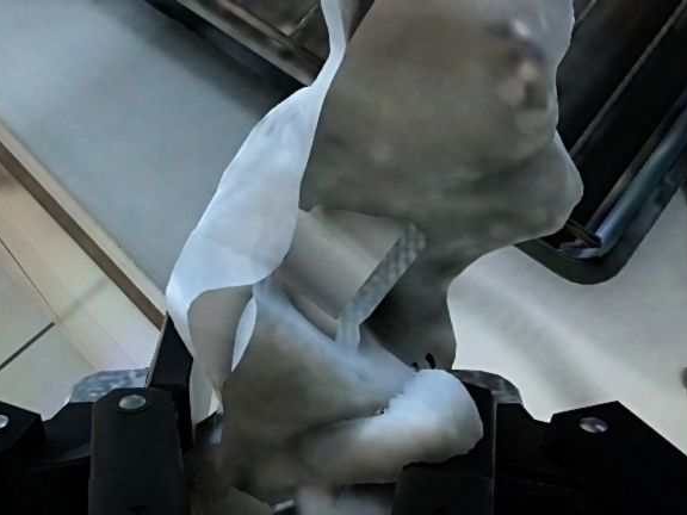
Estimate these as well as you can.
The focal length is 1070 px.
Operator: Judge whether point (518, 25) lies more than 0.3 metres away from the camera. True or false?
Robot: false
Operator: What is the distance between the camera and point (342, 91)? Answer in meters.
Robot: 0.150 metres
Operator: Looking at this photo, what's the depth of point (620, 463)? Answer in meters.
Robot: 0.142 metres
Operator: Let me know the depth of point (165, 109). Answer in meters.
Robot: 0.349 metres
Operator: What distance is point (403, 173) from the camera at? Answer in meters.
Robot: 0.151 metres
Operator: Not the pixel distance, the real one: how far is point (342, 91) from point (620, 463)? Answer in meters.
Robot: 0.063 metres
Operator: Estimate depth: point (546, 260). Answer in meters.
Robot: 0.301 metres
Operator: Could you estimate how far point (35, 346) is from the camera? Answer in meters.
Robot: 1.282 metres
